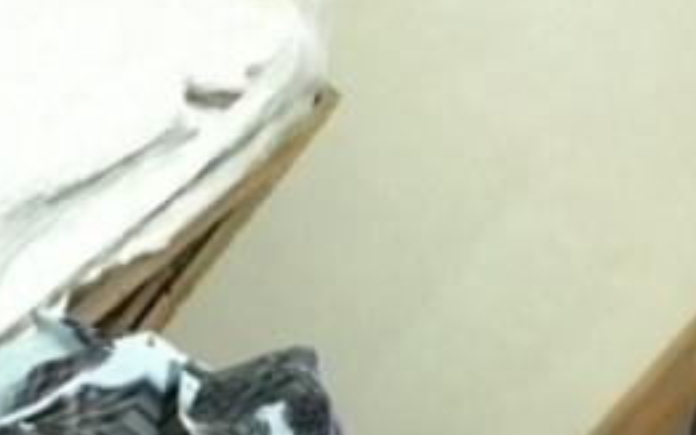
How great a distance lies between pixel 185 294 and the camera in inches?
93.70

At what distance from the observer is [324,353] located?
96.43 inches

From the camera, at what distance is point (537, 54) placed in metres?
2.29

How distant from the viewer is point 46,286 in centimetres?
96.2

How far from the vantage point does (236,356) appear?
247.4cm

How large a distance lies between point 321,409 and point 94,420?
8.8cm

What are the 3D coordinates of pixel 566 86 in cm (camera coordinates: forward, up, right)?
(229.1, 20.3, 34.0)

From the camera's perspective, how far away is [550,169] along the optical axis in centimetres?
232.3

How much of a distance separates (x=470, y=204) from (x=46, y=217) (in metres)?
1.44

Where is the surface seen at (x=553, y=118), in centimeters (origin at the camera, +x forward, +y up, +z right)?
(230.5, 15.4, 32.1)

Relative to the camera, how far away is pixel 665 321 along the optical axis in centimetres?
234.7

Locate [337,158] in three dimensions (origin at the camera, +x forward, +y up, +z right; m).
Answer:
(2.373, 0.093, -0.016)

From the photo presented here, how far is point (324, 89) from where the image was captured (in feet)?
7.49

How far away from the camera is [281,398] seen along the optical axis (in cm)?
58.7
